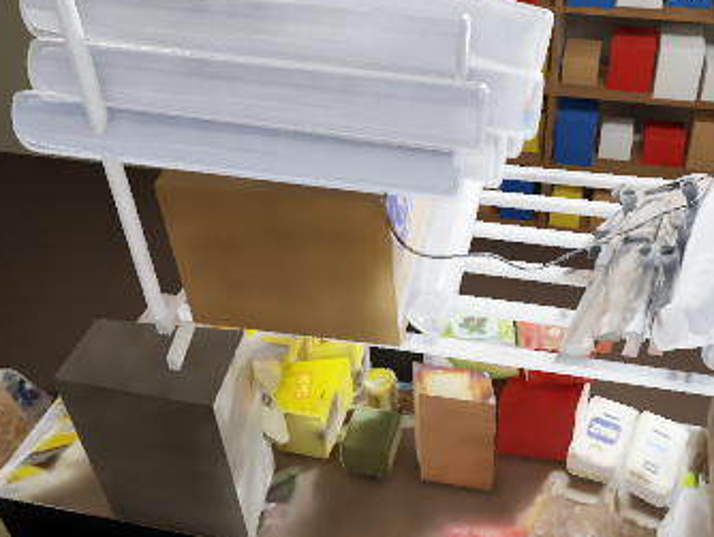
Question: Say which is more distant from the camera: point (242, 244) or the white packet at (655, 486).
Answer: white packet at (655, 486)

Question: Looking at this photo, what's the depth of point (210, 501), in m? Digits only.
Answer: 1.50

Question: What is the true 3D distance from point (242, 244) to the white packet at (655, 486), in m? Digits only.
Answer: 0.93

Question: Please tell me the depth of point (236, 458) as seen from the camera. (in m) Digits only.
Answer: 1.44

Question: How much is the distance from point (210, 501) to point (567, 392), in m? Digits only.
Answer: 0.70

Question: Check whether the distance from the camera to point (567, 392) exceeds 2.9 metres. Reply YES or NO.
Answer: NO

